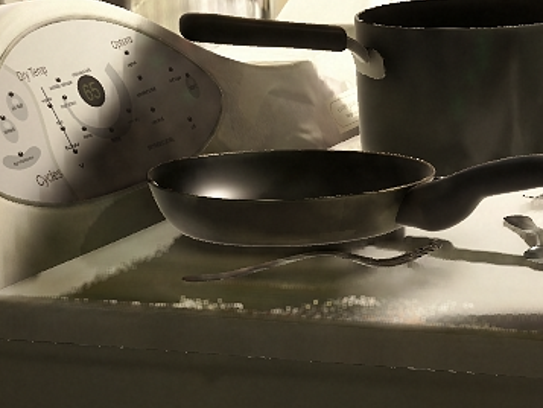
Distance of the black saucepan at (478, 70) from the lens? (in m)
1.96
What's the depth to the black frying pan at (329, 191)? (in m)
1.92
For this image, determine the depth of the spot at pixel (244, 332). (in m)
1.59
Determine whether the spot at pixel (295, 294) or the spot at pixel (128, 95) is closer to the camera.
spot at pixel (295, 294)
